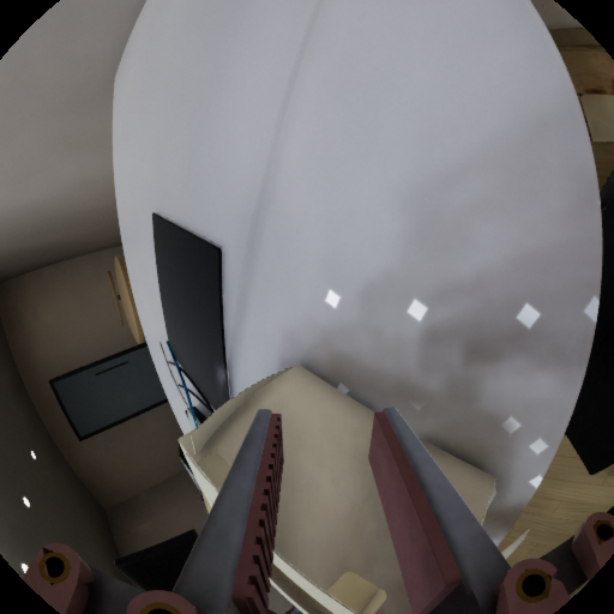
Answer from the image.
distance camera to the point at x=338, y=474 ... 9.5 cm
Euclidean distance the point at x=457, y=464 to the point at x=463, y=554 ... 8.9 cm
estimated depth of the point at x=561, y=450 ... 63.0 cm
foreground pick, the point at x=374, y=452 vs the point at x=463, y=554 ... The point at x=463, y=554
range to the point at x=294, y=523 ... 7.4 cm
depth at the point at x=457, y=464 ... 9.5 cm
